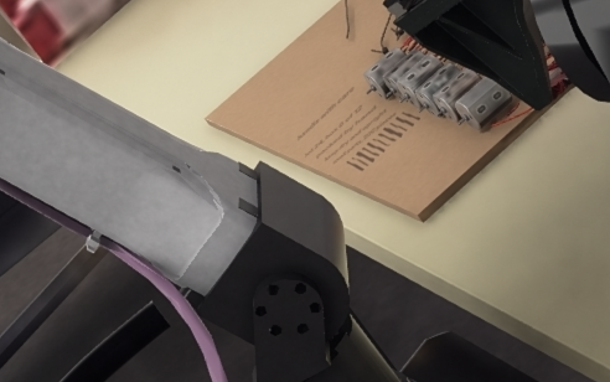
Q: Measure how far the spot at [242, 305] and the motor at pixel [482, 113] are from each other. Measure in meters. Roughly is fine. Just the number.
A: 0.3
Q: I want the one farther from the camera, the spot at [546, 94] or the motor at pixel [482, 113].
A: motor at pixel [482, 113]
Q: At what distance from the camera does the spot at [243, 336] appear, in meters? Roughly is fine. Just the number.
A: 1.4
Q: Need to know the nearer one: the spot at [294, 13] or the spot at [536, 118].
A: spot at [536, 118]
